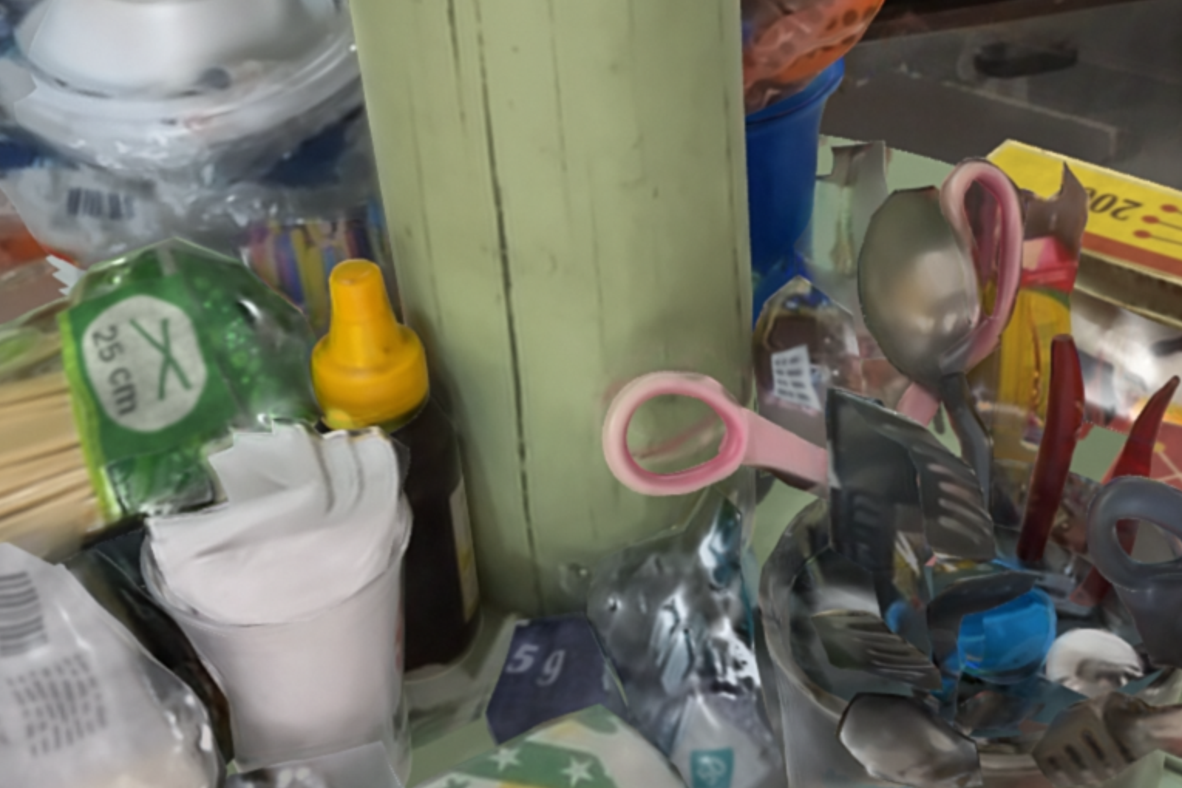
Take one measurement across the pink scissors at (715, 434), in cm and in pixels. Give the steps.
Actual size ≈ 3.0 cm
Edge pixels: (714, 481), (717, 381)
Size in pixels = √((717 − 714)² + (481 − 381)²) = 100 px
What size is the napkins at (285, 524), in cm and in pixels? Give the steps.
Actual size ≈ 6.3 cm
Edge pixels: (182, 513), (393, 536)
Size in pixels = √((393 − 182)² + (536 − 513)²) = 212 px
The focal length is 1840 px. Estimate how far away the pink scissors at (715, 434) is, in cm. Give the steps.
Depth = focal length × actual size ÷ size in pixels = 1840 × 3.0 ÷ 100 = 55.2 cm
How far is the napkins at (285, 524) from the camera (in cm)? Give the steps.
Depth = focal length × actual size ÷ size in pixels = 1840 × 6.3 ÷ 212 = 54.7 cm
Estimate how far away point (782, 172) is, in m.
0.73
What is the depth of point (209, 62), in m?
0.64
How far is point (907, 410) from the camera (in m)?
0.59
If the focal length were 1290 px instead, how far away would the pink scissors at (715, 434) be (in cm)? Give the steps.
Depth = focal length × actual size ÷ size in pixels = 1290 × 3.0 ÷ 100 = 38.7 cm
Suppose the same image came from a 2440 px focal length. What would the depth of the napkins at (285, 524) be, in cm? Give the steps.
Depth = focal length × actual size ÷ size in pixels = 2440 × 6.3 ÷ 212 = 72.5 cm
